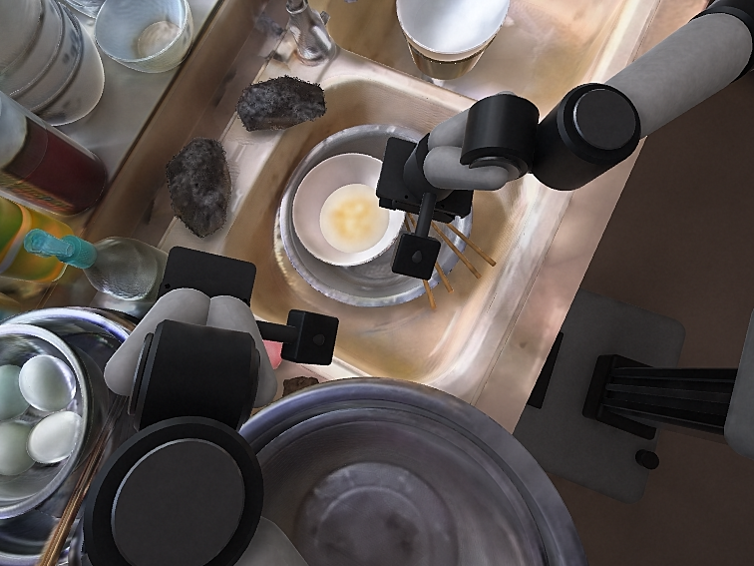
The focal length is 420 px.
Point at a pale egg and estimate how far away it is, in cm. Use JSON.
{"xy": [59, 385], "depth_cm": 41.1}
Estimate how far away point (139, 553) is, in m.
0.146
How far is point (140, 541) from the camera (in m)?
0.147
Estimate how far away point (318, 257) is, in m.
0.582
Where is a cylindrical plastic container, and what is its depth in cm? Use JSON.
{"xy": [18, 148], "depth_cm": 39.0}
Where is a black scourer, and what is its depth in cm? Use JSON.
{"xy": [201, 202], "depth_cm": 51.4}
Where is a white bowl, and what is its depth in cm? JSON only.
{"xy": [339, 225], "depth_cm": 63.2}
